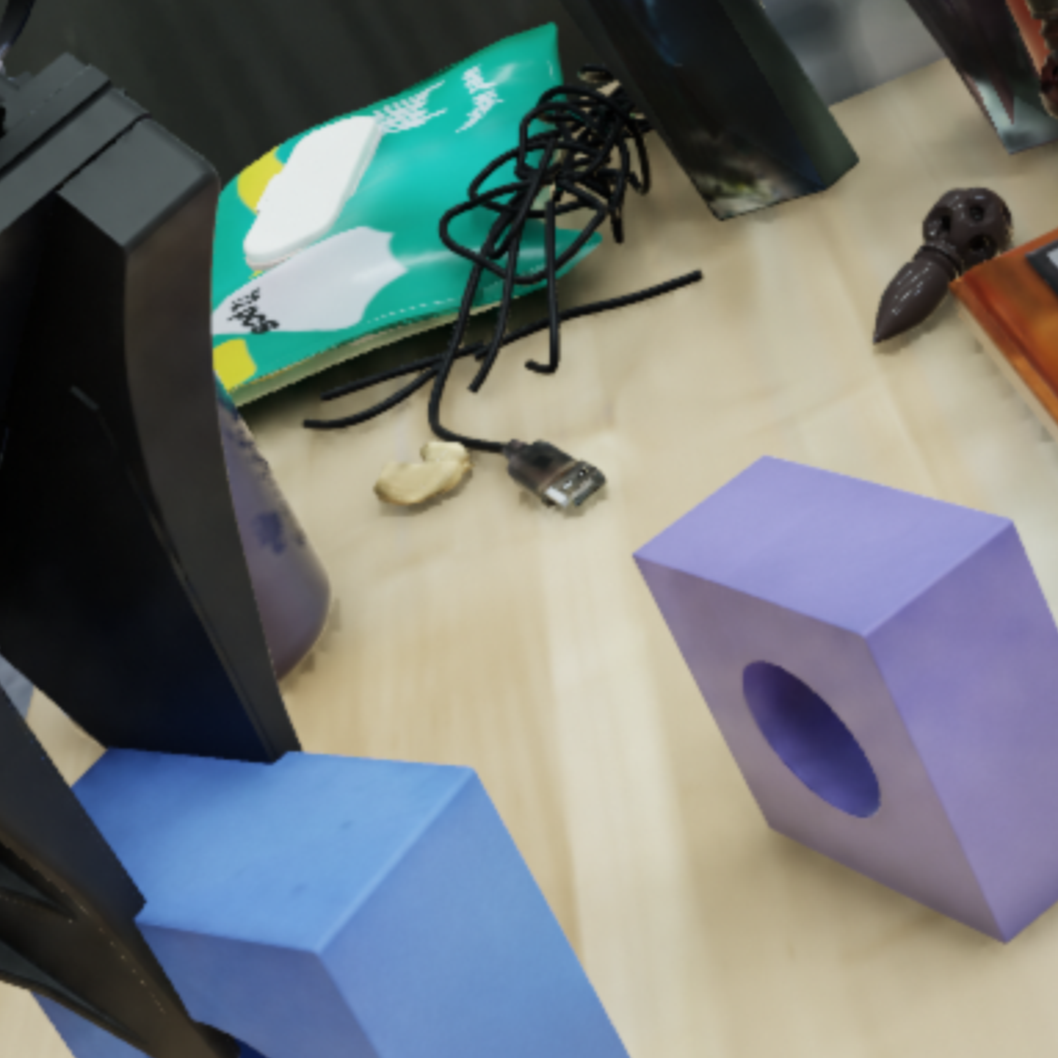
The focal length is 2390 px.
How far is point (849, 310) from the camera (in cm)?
70.3
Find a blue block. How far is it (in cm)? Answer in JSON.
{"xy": [404, 1037], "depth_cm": 30.4}
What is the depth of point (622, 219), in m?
0.854
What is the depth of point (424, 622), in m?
0.676
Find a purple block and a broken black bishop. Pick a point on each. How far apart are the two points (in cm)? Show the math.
Purple block: at (951, 686), depth ≈ 42.9 cm
Broken black bishop: at (982, 222), depth ≈ 66.6 cm
Offset in the image plane ≈ 15.1 cm
Depth offset = 66.6 - 42.9 = 23.7 cm
Total distance = √(offset in the image plane² + depth offset²) = √(15.1² + 23.7²) = 28.1 cm
